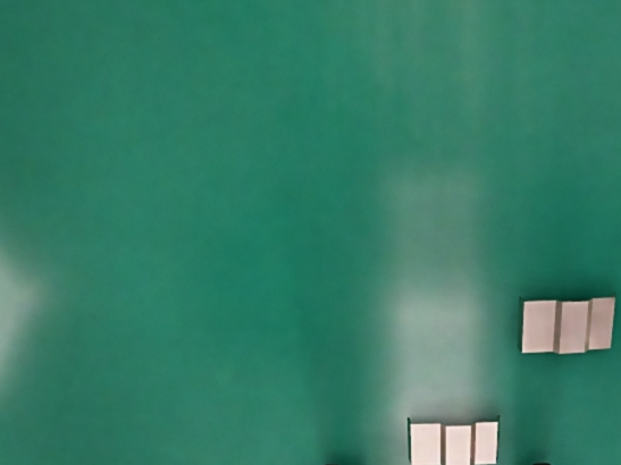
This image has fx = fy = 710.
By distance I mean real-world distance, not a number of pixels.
the spot at pixel <441, 301>–the spot at pixel <405, 294> distance: 0.006 m
more distant: the spot at pixel <361, 213> or the spot at pixel <148, 402>: the spot at pixel <148, 402>
depth excess of the spot at pixel <277, 412> over the spot at pixel <488, 47>: 0.029 m
the spot at pixel <405, 294> camera distance: 0.122 m
Distance (the spot at pixel <148, 402>, the spot at pixel <361, 213>): 0.060 m
the spot at pixel <441, 301> distance to camera: 0.122 m
the spot at pixel <488, 47>–the spot at pixel <277, 412> distance: 0.078 m
